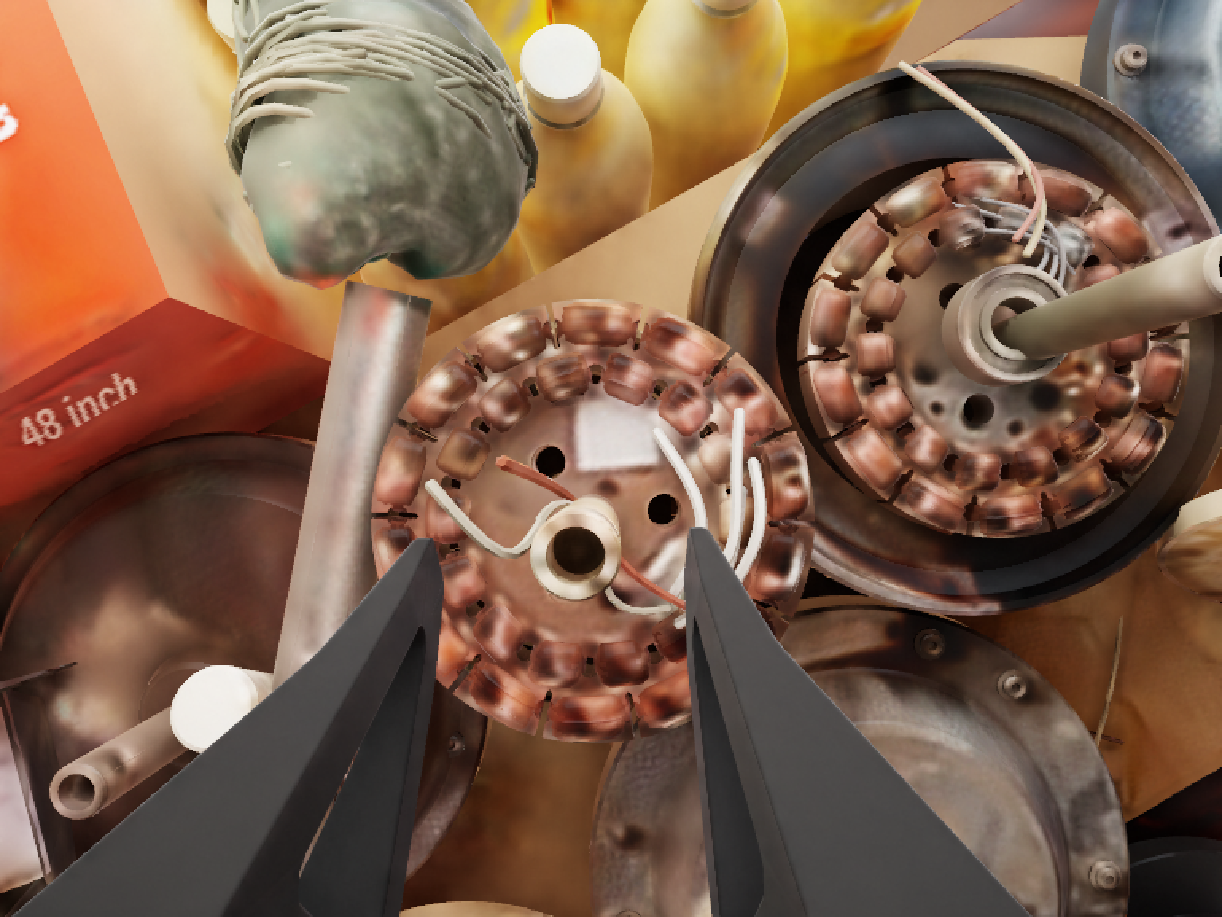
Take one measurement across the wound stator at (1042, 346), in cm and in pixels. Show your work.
True span ≈ 12.2 cm
Opposite edges: (827, 256), (1181, 404)
Span in pixels = √((1181 - 827)² + (404 - 256)²) = 384 px
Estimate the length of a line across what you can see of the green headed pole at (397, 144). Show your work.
True span ≈ 8.8 cm
Opposite edges: (224, 144), (536, 144)
Span in pixels = 536 - 224 = 312 px
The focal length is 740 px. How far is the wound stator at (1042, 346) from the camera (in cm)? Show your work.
Depth = focal length × true span / span in pixels = 740 × 12.2 / 384 = 23.5 cm
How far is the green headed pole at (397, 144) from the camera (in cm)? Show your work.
Depth = focal length × true span / span in pixels = 740 × 8.8 / 312 = 20.9 cm
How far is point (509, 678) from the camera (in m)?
0.213
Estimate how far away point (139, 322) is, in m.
0.204
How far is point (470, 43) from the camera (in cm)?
21.1
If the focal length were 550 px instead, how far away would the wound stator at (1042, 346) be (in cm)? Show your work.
Depth = focal length × true span / span in pixels = 550 × 12.2 / 384 = 17.5 cm
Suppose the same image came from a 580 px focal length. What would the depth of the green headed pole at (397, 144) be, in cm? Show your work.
Depth = focal length × true span / span in pixels = 580 × 8.8 / 312 = 16.4 cm
